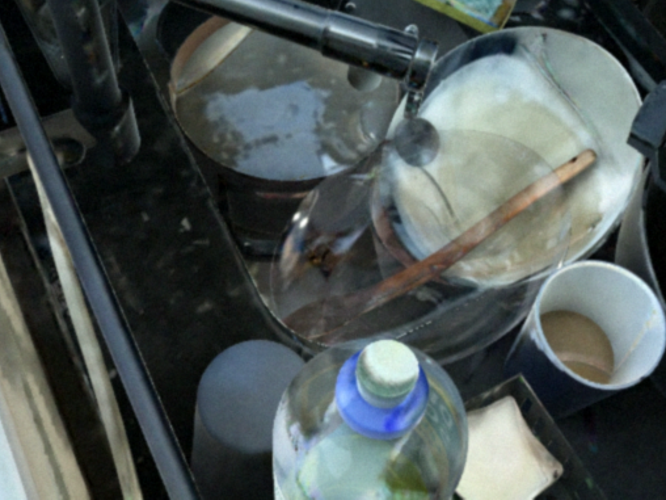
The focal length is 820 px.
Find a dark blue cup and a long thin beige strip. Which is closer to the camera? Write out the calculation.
Dark blue cup: pixel (574, 343), depth ≈ 53.8 cm
Long thin beige strip: pixel (126, 480), depth ≈ 34.4 cm
Depths: 34.4 < 53.8
Answer: long thin beige strip
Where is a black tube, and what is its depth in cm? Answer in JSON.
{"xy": [83, 49], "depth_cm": 43.3}
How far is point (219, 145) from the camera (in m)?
0.700
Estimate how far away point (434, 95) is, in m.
0.717
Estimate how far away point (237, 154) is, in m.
0.697
